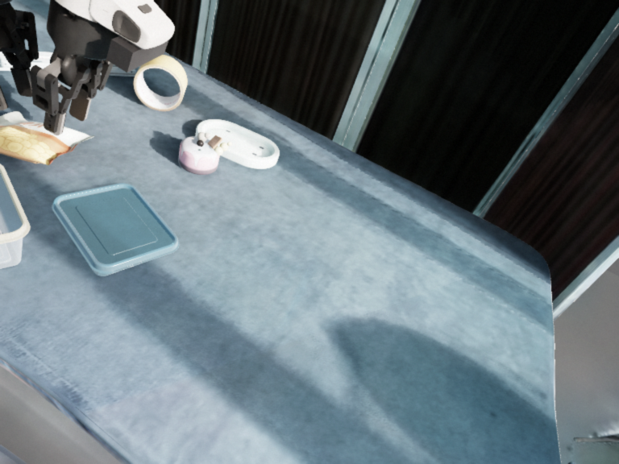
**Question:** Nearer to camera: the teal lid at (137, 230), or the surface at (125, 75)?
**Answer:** teal lid at (137, 230)

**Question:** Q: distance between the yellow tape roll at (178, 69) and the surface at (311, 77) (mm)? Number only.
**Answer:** 343

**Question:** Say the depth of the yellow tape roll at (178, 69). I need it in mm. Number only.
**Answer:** 779

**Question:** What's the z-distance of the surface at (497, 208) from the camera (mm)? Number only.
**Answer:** 1163

